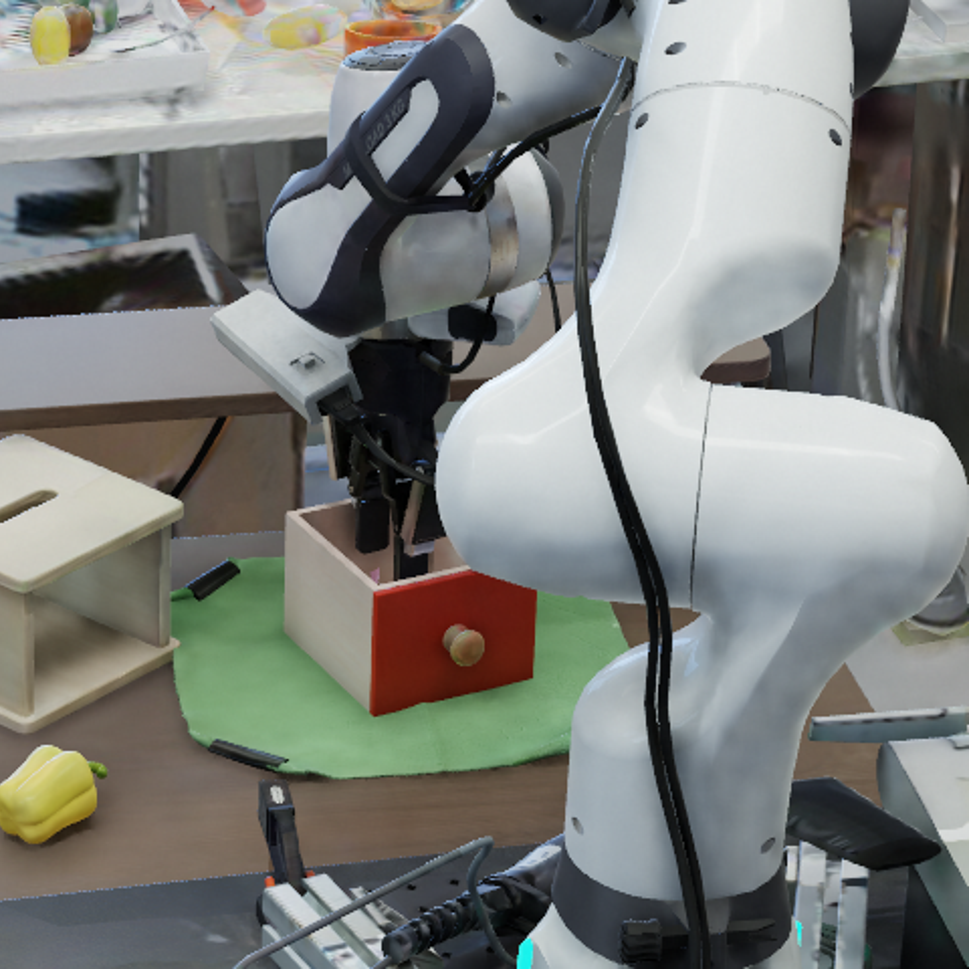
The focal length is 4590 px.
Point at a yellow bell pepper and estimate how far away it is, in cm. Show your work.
Pixel: (31, 788)
Edges: (11, 833), (85, 759)
Apparent size = sqrt((85 - 11)**2 + (833 - 759)**2) = 105 px
Real size ~ 6.3 cm
Distance = focal length * real size / apparent size = 4590 * 6.3 / 105 = 275.4 cm
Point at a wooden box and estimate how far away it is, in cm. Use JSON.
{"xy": [53, 616], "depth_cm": 299.3}
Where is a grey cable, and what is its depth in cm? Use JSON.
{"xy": [487, 844], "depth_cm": 245.5}
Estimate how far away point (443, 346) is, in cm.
285.9
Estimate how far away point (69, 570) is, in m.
2.846
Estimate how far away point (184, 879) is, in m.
2.717
